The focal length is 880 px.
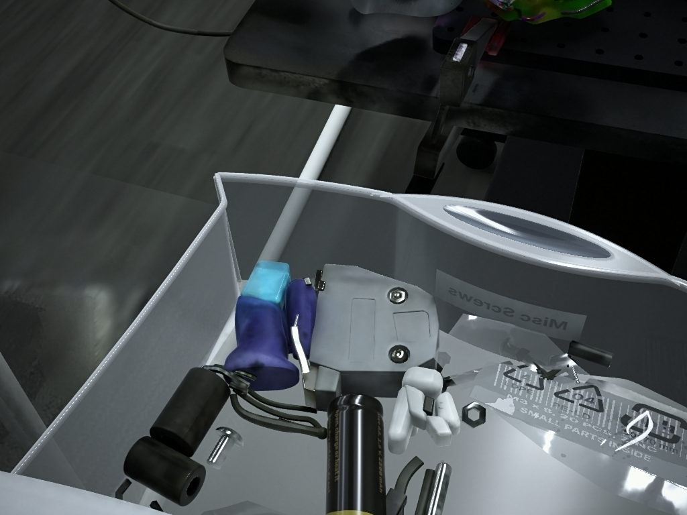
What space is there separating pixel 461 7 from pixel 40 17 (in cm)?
168.9

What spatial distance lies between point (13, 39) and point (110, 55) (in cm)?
25.1

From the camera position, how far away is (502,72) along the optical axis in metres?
0.595

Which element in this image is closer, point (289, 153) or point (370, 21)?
point (370, 21)

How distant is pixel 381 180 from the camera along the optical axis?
1.653m

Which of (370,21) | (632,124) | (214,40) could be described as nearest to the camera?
(632,124)

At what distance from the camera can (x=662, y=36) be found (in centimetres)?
59.1

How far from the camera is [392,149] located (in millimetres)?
1707

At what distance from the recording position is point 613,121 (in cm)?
55.6

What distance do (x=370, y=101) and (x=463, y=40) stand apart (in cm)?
8.5

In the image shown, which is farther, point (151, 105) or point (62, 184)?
point (151, 105)

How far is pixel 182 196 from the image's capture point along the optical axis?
1650mm

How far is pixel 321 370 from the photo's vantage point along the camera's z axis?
0.224 meters

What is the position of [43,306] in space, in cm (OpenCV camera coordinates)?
(-51.1, 8.3, 149.2)

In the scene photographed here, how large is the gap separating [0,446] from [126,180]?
1.891 feet

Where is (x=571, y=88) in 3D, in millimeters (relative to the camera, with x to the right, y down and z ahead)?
(151, -112, 580)

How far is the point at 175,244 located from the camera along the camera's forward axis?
1.571m
